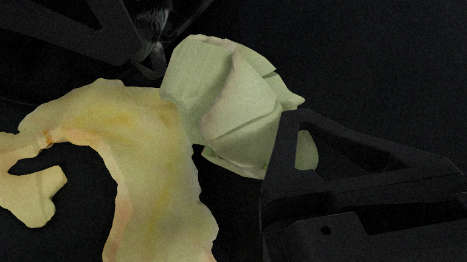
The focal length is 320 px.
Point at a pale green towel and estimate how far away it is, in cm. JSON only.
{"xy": [239, 112], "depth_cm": 16.2}
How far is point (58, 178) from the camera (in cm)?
34.2
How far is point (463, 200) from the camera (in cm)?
7.9
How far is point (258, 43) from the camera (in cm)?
39.0
